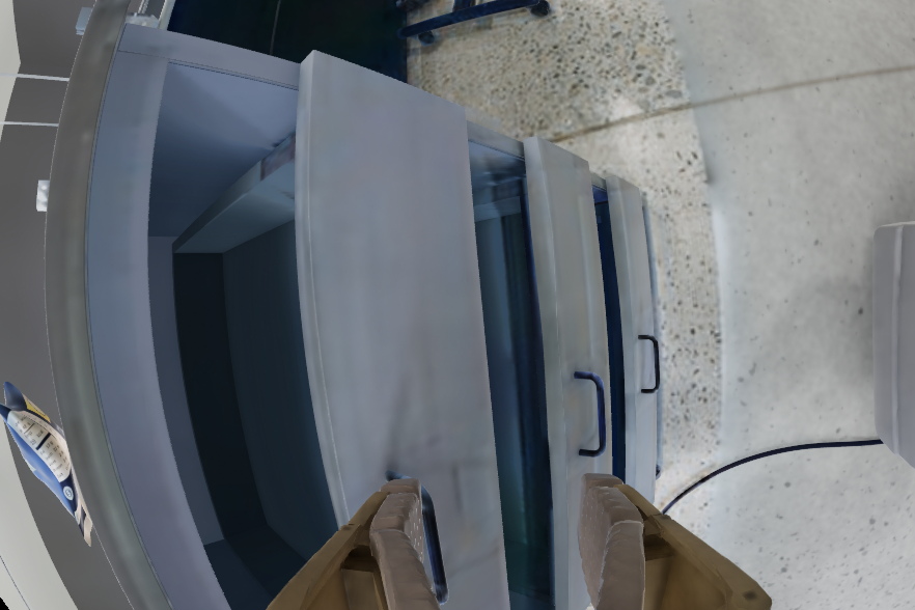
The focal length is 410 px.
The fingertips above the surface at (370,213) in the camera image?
Nope.
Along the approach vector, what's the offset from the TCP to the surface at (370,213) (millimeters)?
~91 millimeters.
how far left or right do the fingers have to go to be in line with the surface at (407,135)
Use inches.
2.2 inches to the left.
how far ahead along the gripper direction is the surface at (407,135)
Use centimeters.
~11.6 centimeters.
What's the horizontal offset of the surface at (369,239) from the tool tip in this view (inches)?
2.8 inches to the left.
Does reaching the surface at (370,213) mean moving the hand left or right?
Left.
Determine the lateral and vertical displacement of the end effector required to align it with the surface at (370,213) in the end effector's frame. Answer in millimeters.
71 millimeters to the left; 123 millimeters up.
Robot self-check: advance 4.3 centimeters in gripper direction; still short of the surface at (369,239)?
Yep.
